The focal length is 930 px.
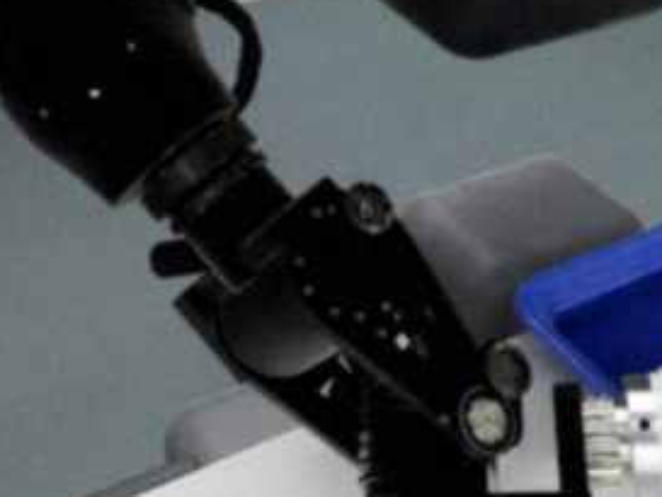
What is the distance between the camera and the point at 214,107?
38.6 cm

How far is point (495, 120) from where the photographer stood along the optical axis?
2.186 m

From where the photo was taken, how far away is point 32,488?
1380 millimetres

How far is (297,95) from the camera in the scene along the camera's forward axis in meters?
2.260

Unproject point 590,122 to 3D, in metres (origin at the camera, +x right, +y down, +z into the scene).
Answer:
(0.621, -0.303, 2.184)

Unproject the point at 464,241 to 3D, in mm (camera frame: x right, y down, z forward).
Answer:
(103, -7, 714)

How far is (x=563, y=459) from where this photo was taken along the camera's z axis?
1.226ft

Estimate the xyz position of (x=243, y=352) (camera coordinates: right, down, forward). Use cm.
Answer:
(-3.8, 4.5, 41.8)

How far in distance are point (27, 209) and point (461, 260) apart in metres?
1.376

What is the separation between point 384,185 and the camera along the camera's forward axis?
1.969 m

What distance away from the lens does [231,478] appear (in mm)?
502

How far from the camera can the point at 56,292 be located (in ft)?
5.577

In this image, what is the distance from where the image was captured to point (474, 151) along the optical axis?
2.077 m

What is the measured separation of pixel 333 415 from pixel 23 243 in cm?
148.8

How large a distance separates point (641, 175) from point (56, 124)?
1826 mm
